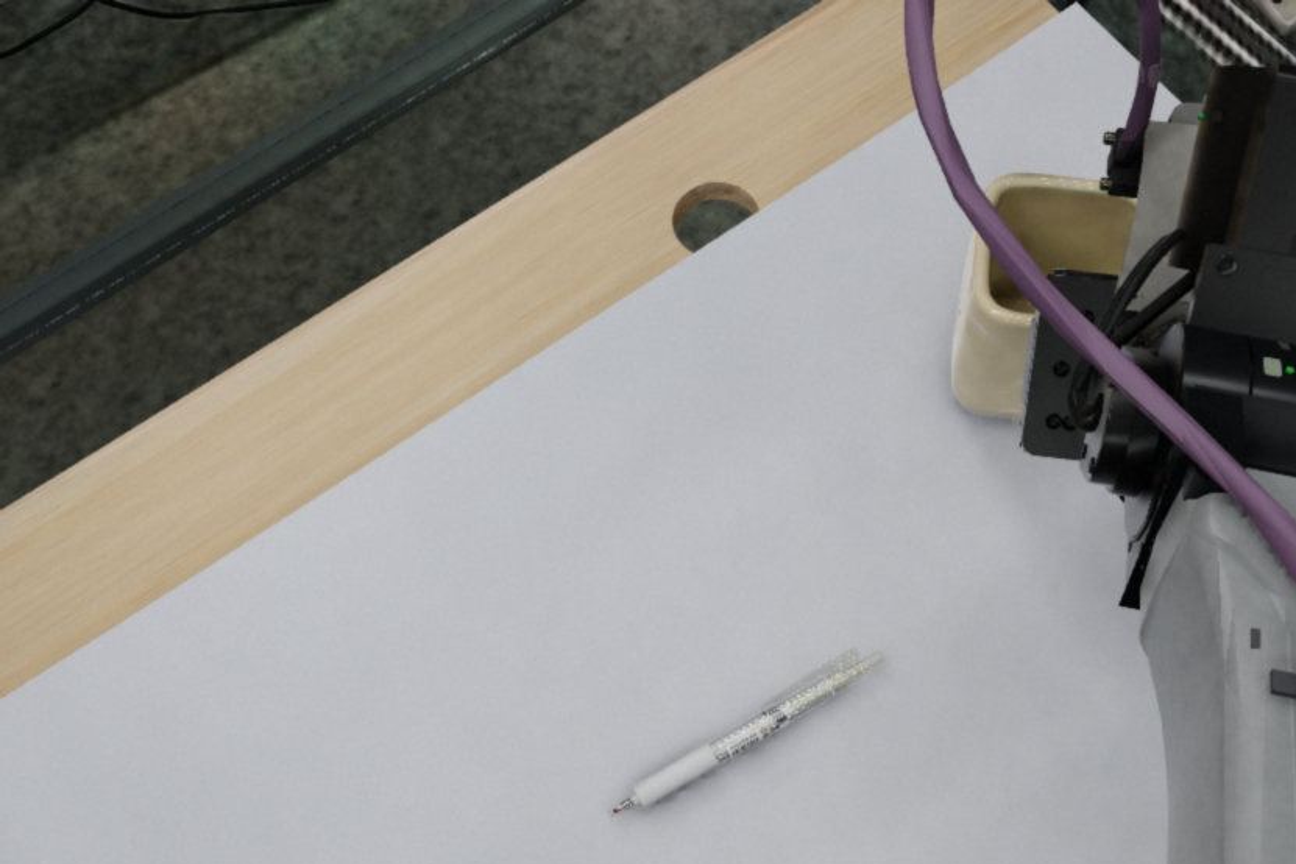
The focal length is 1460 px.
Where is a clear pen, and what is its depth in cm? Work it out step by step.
Pixel: (752, 732)
Endpoints: (639, 798), (862, 659)
Size in pixels = sqrt((862 - 639)**2 + (798 - 659)**2) = 263 px
Actual size ~ 12.2 cm
Depth = focal length * actual size / size in pixels = 1460 * 12.2 / 263 = 67.7 cm
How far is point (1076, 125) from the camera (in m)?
0.82
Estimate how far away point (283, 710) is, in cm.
69.4
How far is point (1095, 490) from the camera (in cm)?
73.9
